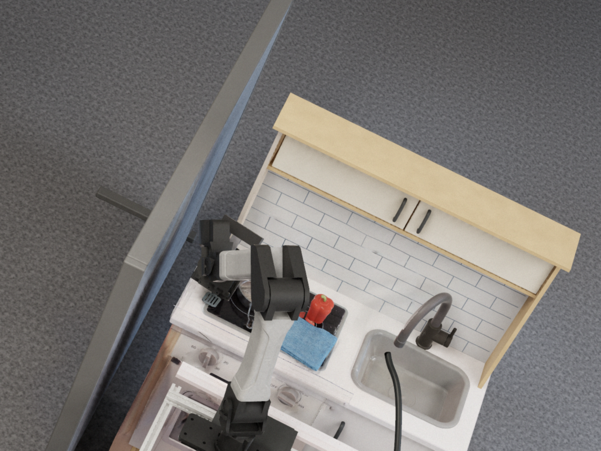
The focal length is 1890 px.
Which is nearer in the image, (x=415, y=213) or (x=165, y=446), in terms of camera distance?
(x=415, y=213)

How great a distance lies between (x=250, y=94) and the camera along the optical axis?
14.877 ft

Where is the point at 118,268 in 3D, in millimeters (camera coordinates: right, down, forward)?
(-458, 108, 4758)

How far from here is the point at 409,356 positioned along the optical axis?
158.11 inches

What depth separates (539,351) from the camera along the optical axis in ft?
16.647

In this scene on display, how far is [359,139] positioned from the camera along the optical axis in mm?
3724

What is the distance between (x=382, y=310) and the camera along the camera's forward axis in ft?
13.250

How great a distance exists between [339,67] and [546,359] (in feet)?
3.685

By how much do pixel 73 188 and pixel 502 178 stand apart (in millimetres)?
1323

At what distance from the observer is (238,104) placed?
162.84 inches

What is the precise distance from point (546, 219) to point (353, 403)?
21.26 inches

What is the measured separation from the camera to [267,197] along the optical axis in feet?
12.902

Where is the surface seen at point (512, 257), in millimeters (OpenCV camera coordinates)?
(422, 64, 3760)

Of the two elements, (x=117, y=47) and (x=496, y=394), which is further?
(x=117, y=47)

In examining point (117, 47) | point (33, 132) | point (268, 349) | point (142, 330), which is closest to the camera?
point (268, 349)

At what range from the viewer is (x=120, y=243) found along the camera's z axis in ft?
15.809

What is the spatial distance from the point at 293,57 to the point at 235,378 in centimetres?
216.3
